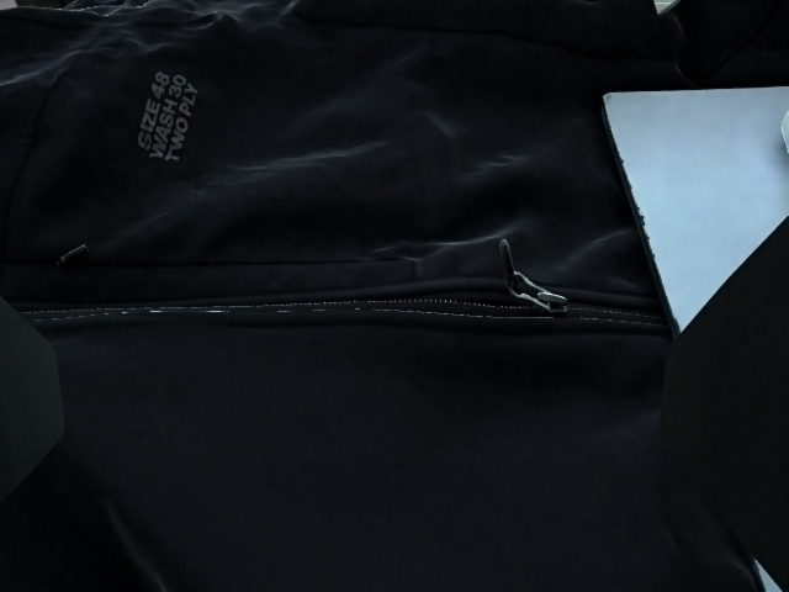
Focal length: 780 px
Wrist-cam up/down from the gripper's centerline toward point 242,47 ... Up.
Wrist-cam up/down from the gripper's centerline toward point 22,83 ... Up.
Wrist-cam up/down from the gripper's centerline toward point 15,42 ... Up.
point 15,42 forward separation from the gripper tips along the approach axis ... 30.8 centimetres.
